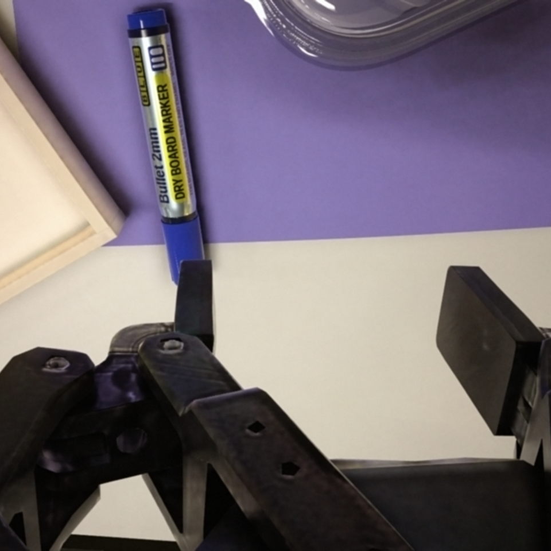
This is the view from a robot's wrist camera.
The separation between the fingertips and the spot at column 539, row 88 measures 230 mm.
The separation between the fingertips and the spot at column 275, row 162 measures 184 mm.
The separation between the fingertips and the spot at column 357, row 276 measures 210 mm.
